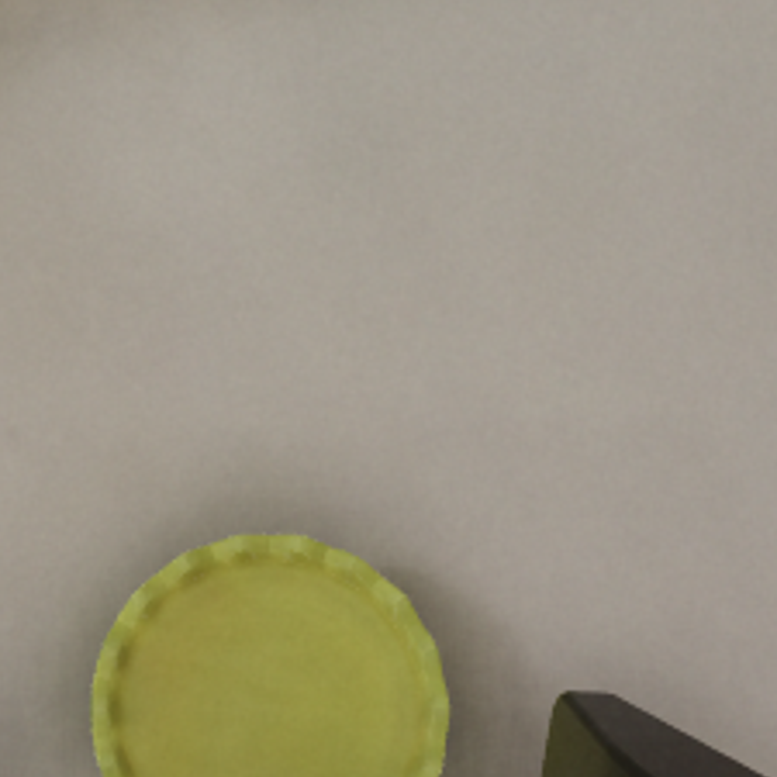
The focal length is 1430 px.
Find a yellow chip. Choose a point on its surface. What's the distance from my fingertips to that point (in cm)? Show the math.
Where the fingertips would meet: pixel (263, 744), depth ~ 11.1 cm
Yellow chip: pixel (277, 692), depth ~ 12.8 cm
Ahead = object depth - fingertip depth = 12.8 - 11.1 = 1.7 cm
Right of the fingertips ~ 0.2 cm
Down from the fingertips ~ -0.3 cm
Straight-line distance = sqrt(ahead**2 + right**2 + down**2) = sqrt(1.7**2 + 0.2**2 + (-0.3)**2) = 1.7 cm
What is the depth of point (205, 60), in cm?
14.5
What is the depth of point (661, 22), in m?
0.15
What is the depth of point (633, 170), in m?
0.14
